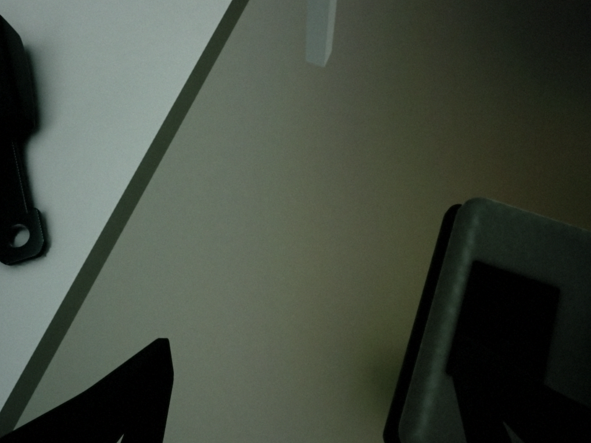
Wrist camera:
Q1. What is the true 3D distance from point column 578, row 349 to point column 433, row 421? Use cm.
A1. Estimated: 27.0cm.

Q2. Any idea how far point column 387, row 438 is from point column 105, row 384? Use cm.
A2. They're about 85.0cm apart.

Q3. Please report the distance between the lens and point column 387, row 438. Use cm.
A3. The camera is 84.9cm from point column 387, row 438.

Q4. Point column 433, row 421 — depth? Use cm.
A4. Its depth is about 76.6cm.

Q5. Which is farther from the spot the photo was taken from, point column 578, row 349 or point column 151, row 112?
A5. Point column 578, row 349 is more distant.

